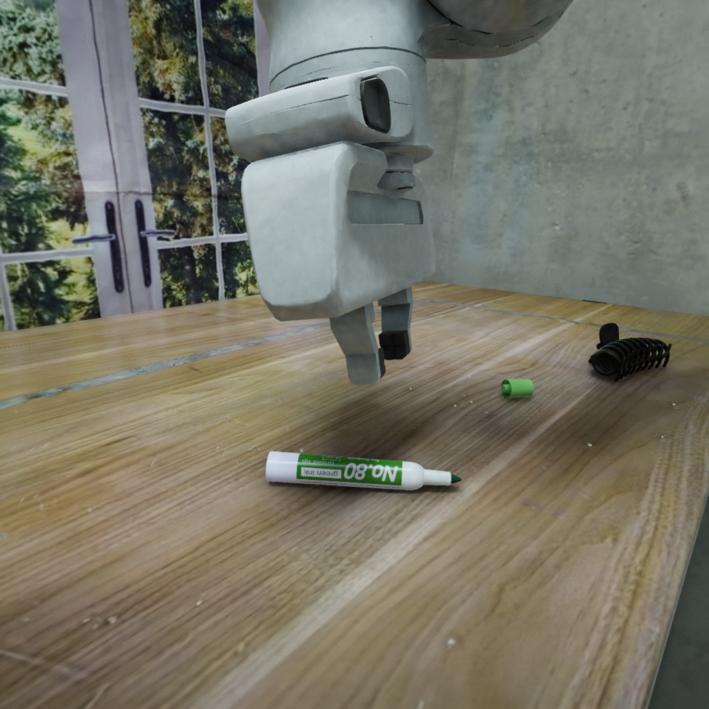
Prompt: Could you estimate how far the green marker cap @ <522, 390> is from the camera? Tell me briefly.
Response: That's 18.4 in.

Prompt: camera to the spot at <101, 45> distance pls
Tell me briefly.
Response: I'd say 26.9 in.

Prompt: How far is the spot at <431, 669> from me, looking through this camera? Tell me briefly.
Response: The spot at <431, 669> sits about 7.6 in away.

